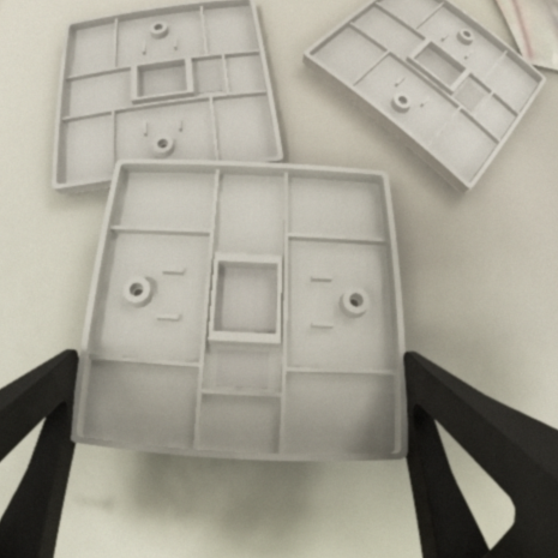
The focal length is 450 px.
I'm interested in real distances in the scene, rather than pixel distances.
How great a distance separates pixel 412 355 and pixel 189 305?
63mm

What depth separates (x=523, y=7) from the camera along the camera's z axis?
0.650 ft

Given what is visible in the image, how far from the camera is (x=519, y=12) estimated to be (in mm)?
197

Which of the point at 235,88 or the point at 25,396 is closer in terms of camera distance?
the point at 25,396

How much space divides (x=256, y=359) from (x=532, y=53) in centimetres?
21.1

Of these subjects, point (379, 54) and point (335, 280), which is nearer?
point (335, 280)

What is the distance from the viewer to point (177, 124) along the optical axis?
6.59 inches

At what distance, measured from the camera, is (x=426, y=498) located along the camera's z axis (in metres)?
0.098

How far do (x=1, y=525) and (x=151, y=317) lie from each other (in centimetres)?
7.0

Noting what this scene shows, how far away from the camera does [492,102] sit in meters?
0.182

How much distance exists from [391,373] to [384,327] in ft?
0.046

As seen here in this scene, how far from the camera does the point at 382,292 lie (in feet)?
0.434

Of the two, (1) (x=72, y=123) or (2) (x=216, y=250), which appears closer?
(2) (x=216, y=250)

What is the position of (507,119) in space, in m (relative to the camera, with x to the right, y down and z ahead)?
(0.106, -0.072, 0.181)

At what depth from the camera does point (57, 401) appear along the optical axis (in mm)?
96

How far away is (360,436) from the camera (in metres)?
0.116

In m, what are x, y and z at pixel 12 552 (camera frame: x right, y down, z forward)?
(-0.060, 0.065, 0.078)
